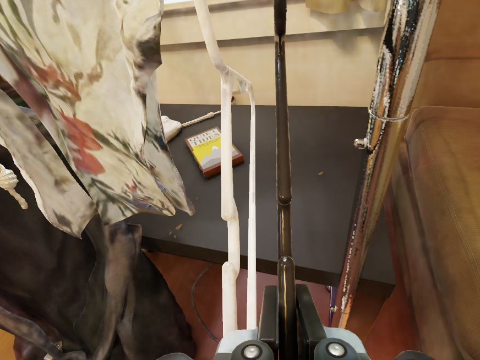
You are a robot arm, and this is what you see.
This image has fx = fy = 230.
Advance the TCP 73 mm along its approach direction: would it remain short of the cream rope near (3, 179)? (Y/N)
=> Y.
Which way in the onboard image, up or down, gets the tool pointing at the cream rope near (3, 179)?
=> Up.
Is the tool tip left of the cream rope near (3, 179)? (Y/N)
=> N.
